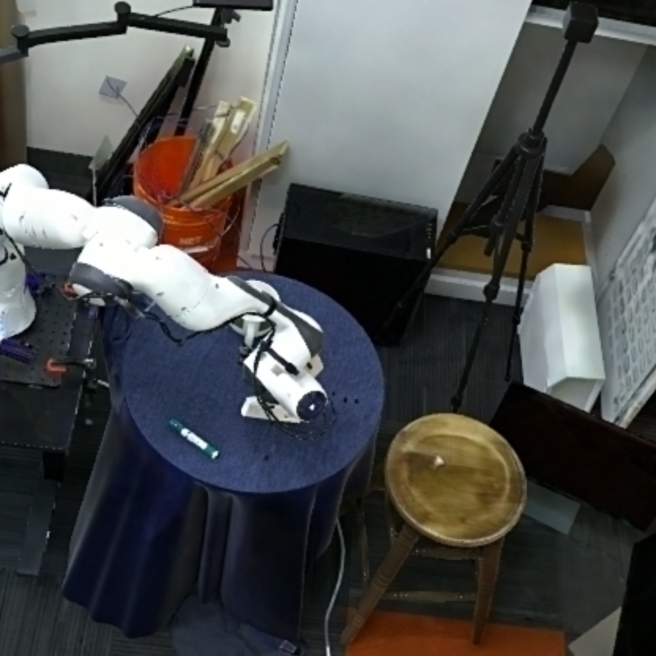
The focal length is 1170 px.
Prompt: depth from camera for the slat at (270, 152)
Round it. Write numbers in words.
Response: Three hundred thirty-one centimetres

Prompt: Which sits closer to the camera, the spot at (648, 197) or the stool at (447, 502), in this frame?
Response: The stool at (447, 502)

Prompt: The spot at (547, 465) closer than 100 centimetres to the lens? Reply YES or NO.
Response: NO

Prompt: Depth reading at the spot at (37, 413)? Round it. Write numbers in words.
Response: Two hundred fifty centimetres

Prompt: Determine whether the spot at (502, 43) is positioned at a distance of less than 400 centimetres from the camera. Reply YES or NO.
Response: YES

